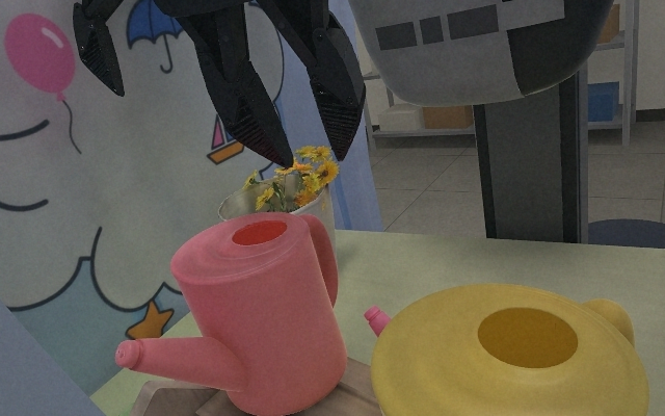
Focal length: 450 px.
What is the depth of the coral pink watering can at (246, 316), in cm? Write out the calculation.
Actual size ≈ 12.7 cm
Opposite edges: (220, 389), (284, 212)
Size in the image = √((284 − 220)² + (389 − 212)²) = 188 px
Distance = focal length × actual size ÷ size in the image = 450 × 12.7 ÷ 188 = 30.4 cm
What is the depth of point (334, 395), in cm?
32.5
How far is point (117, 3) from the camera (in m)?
0.487
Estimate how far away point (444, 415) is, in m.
0.155
